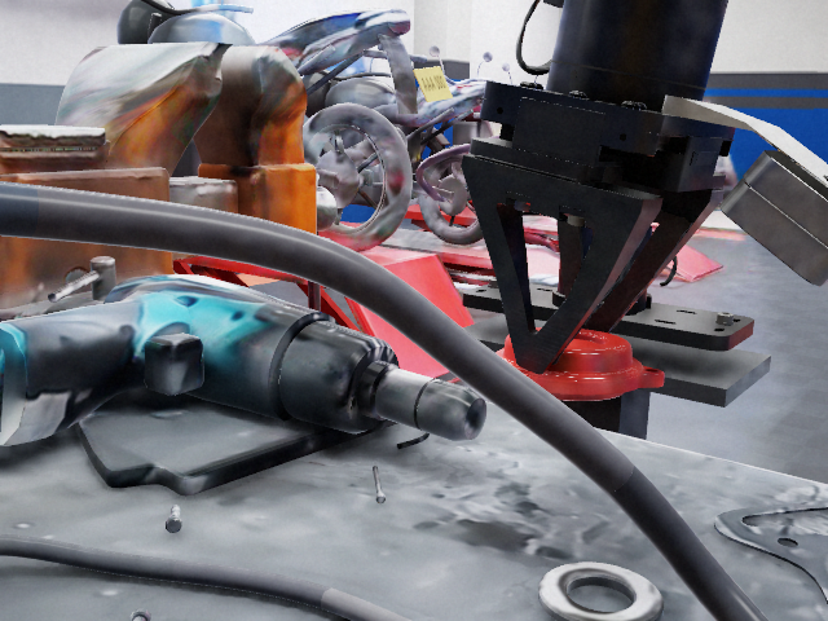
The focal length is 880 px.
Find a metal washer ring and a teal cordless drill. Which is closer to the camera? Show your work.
Metal washer ring: at (647, 610), depth ≈ 29.9 cm
Teal cordless drill: at (193, 322), depth ≈ 46.6 cm
Comparison: 29.9 < 46.6
Answer: metal washer ring
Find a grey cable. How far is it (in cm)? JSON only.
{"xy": [701, 576], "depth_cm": 16.5}
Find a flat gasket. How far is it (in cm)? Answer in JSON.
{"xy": [811, 549], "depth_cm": 34.8}
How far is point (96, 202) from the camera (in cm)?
13.0
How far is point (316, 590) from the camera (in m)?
0.301
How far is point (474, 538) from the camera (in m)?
0.356
